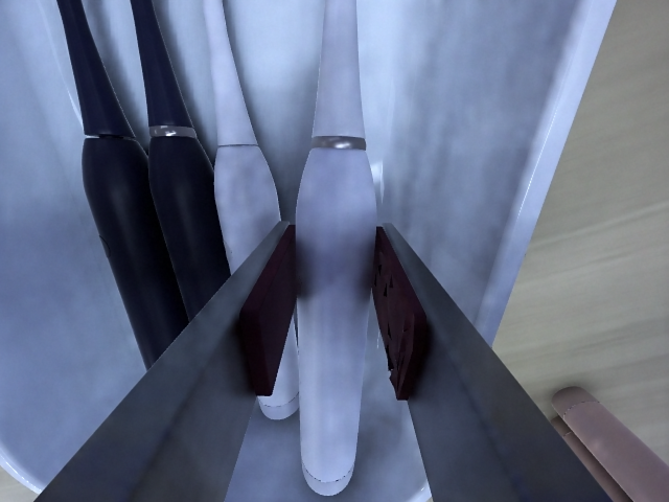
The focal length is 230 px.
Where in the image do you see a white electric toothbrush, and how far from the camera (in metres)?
(346,279), 0.063 metres

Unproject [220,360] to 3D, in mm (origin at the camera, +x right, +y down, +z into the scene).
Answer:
(-15, 14, 31)

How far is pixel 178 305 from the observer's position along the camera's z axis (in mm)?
107

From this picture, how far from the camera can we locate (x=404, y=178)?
0.326 feet

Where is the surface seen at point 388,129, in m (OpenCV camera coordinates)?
(0.022, -0.050, 0.096)

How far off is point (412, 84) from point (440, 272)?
0.232 ft

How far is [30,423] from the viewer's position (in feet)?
0.29

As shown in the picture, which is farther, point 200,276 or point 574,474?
point 200,276

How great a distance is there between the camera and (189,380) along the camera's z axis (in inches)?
1.02

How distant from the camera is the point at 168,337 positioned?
107 mm

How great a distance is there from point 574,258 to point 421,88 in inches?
4.73

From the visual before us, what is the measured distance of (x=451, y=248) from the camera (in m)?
0.07

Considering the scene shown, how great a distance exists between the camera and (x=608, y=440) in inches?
5.09

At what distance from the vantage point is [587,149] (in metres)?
0.10

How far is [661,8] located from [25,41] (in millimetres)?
227

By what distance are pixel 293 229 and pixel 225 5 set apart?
0.08 m

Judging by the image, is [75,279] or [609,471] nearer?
[75,279]

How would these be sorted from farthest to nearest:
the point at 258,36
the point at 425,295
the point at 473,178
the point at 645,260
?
the point at 645,260 → the point at 258,36 → the point at 473,178 → the point at 425,295
